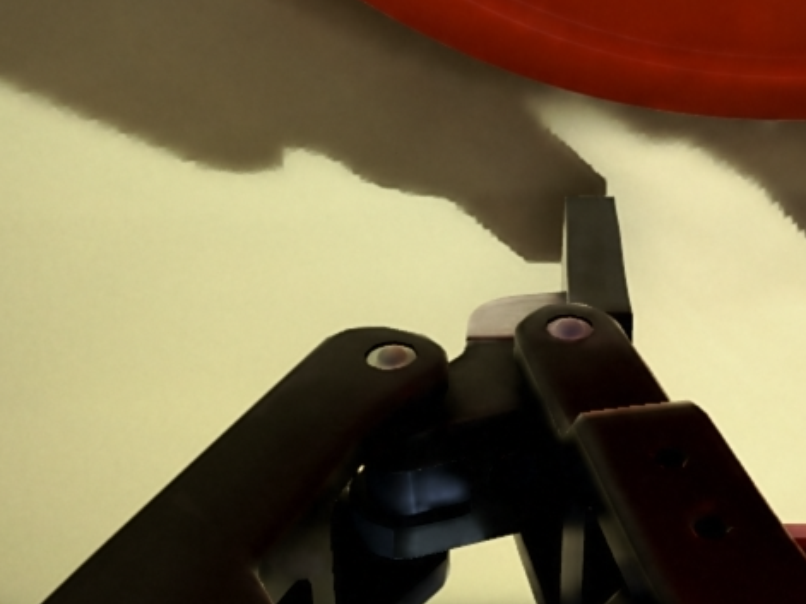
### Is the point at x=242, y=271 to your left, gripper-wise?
yep

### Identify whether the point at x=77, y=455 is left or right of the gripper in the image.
left

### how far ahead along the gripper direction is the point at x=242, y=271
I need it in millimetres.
8 millimetres

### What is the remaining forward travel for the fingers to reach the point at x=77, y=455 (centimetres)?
3.1 centimetres

